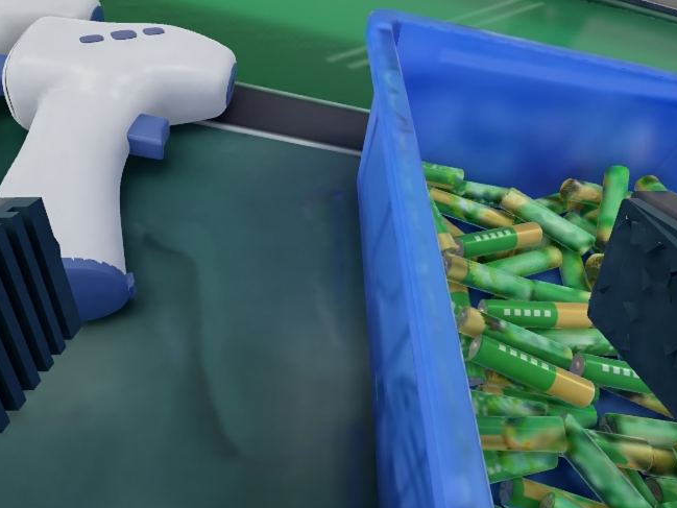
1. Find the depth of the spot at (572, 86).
It's about 20.4 centimetres away.
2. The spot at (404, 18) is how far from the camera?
Estimated at 18.2 centimetres.
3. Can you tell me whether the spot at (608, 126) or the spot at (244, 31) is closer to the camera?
The spot at (608, 126), I think.
